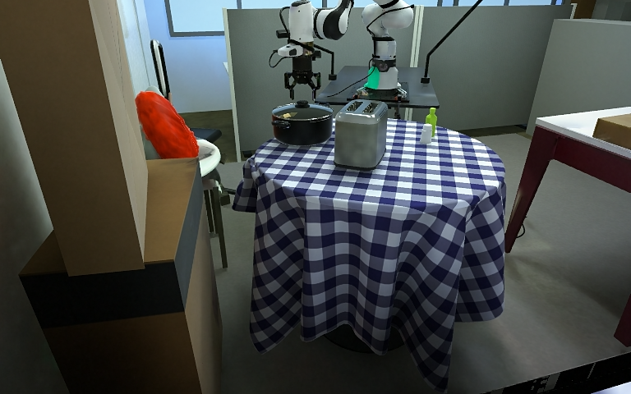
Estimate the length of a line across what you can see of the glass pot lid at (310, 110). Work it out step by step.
True size ≈ 24.3 cm
Edge pixels: (272, 110), (333, 110)
Apparent size = 333 - 272 = 61 px
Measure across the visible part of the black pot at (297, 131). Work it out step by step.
True size ≈ 23.1 cm
Edge pixels: (273, 130), (332, 130)
Apparent size = 332 - 273 = 59 px
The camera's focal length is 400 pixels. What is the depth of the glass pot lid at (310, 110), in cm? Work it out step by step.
Depth = focal length × true size / apparent size = 400 × 24.3 / 61 = 159.3 cm
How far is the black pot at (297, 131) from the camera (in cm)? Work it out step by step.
Depth = focal length × true size / apparent size = 400 × 23.1 / 59 = 156.6 cm
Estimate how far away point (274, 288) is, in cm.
139.3
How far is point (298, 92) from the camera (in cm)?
335.3
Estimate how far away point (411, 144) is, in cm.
155.7
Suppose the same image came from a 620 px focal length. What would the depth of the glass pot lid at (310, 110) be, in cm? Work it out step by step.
Depth = focal length × true size / apparent size = 620 × 24.3 / 61 = 247.0 cm
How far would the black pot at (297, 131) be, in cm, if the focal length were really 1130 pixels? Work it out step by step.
Depth = focal length × true size / apparent size = 1130 × 23.1 / 59 = 442.4 cm
